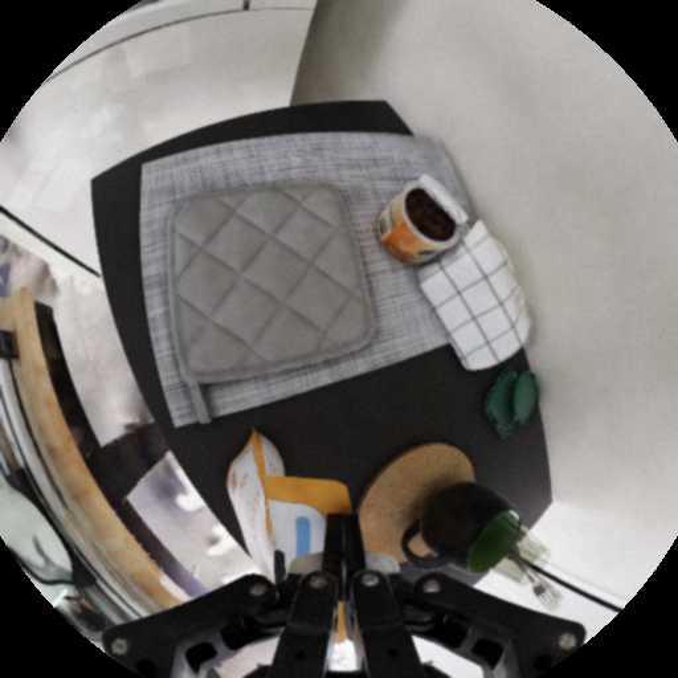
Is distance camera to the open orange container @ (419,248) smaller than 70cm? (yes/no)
yes

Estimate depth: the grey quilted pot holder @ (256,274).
~25.6cm

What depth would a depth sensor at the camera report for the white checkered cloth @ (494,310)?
~28.2cm

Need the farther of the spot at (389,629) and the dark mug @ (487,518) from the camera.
the dark mug @ (487,518)

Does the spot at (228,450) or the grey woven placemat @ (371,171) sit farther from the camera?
the grey woven placemat @ (371,171)

